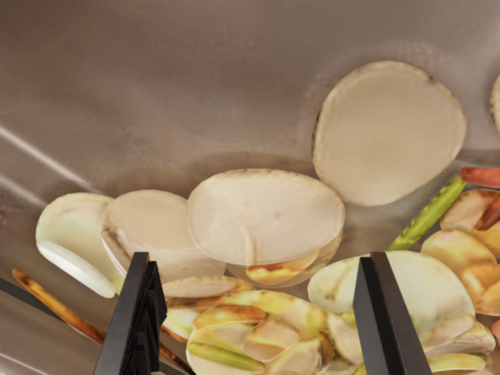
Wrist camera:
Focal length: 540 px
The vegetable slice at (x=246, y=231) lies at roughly 6.7 inches from the camera.
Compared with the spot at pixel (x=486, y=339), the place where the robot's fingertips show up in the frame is higher.
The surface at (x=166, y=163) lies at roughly 6.7 inches from the camera.
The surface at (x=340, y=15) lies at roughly 5.2 inches from the camera.
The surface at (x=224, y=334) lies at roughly 7.6 inches from the camera.
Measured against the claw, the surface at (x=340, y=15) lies right.
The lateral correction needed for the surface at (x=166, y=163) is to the left.
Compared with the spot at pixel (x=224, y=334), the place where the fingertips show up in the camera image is higher.
